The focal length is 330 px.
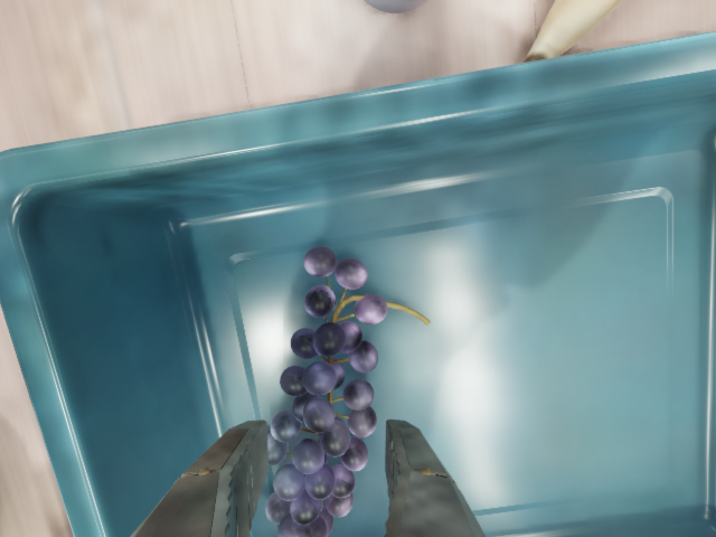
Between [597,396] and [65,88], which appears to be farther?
[597,396]

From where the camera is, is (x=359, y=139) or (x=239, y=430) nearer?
(x=359, y=139)

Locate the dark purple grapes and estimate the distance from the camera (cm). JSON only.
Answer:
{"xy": [308, 483], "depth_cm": 16.9}

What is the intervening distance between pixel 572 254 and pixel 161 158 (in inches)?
7.71

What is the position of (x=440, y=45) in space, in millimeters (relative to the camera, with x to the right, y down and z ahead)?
(41, -113, 168)

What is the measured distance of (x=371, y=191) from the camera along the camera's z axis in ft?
0.568

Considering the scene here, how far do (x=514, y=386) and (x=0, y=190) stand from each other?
23.9 centimetres

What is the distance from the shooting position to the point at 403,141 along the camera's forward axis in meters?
0.111

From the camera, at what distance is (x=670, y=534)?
20.8 centimetres

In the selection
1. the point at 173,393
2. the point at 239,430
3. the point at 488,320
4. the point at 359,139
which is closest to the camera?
the point at 359,139

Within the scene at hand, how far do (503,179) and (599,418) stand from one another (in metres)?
0.151

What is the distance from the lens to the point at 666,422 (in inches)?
7.87

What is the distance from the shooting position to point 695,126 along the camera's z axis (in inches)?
6.67

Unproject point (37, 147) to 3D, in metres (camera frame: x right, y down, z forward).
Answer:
(-0.096, -0.036, 0.096)

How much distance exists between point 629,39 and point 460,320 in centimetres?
16.5

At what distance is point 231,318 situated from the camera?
181 millimetres

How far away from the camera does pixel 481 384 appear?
192 millimetres

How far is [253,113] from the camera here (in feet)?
0.316
